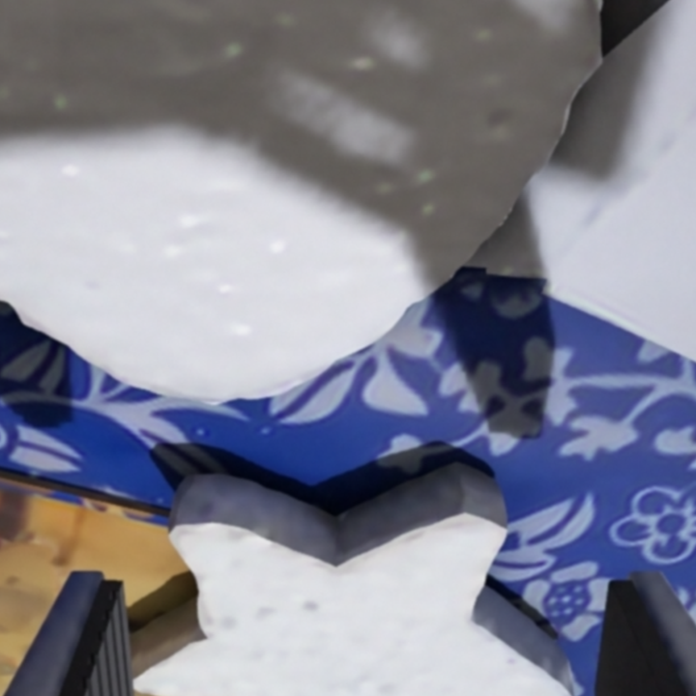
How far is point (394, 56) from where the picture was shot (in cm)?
11.1

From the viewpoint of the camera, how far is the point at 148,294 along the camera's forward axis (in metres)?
0.127

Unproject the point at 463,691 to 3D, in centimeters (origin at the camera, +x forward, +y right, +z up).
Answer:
(18.1, 2.2, -6.5)

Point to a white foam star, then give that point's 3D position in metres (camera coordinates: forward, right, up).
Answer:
(278, 629), at (0.170, -0.012, -0.050)

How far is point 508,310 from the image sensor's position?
14.9cm

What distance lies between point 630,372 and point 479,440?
2.7 cm

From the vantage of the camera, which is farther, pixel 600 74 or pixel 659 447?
pixel 659 447

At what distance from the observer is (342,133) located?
4.56 inches

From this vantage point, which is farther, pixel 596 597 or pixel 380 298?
pixel 596 597

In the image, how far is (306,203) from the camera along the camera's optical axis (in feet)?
0.397

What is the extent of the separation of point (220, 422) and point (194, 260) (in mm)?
42

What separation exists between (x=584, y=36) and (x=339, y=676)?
0.121m

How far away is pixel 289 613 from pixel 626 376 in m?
0.070

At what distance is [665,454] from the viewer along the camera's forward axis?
0.164m

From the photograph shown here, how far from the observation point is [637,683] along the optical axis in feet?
0.391

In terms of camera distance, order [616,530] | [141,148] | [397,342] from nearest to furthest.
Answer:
[141,148], [397,342], [616,530]

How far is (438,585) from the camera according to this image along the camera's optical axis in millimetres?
164

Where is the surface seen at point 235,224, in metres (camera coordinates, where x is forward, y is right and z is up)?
(0.122, -0.014, 0.016)
